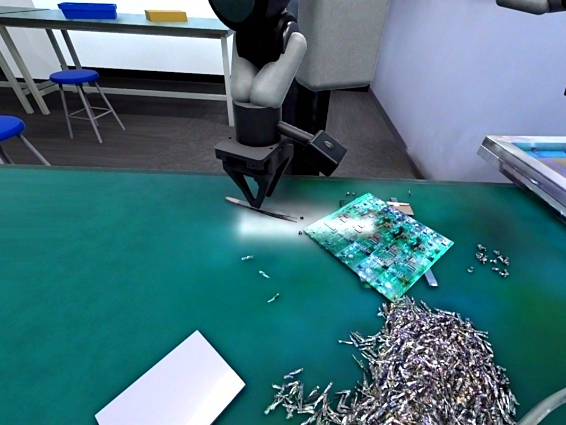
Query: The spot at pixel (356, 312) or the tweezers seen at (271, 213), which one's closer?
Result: Of the tweezers seen at (271, 213) and the spot at pixel (356, 312), the camera is closer to the spot at pixel (356, 312).
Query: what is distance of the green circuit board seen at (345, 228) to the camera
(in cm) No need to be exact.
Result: From the viewpoint of this photo, the green circuit board seen at (345, 228) is 38cm away.
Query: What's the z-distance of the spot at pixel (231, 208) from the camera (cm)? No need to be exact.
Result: Along the camera's viewing axis, the spot at pixel (231, 208) is 42cm out.
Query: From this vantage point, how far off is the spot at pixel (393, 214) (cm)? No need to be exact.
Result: The range from the camera to the spot at pixel (393, 214) is 41cm.
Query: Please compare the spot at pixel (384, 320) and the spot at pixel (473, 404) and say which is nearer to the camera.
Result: Checking the spot at pixel (384, 320) against the spot at pixel (473, 404), the one with less depth is the spot at pixel (473, 404).
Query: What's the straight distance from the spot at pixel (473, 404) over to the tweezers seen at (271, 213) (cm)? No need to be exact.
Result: The straight-line distance between the spot at pixel (473, 404) and the tweezers seen at (271, 213) is 30cm.
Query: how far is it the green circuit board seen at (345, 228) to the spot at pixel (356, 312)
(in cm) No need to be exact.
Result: The vector from the green circuit board seen at (345, 228) to the spot at pixel (356, 312) has a length of 13cm.
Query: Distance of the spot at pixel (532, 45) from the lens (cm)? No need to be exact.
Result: In this image, the depth of the spot at pixel (532, 45) is roughly 104cm.
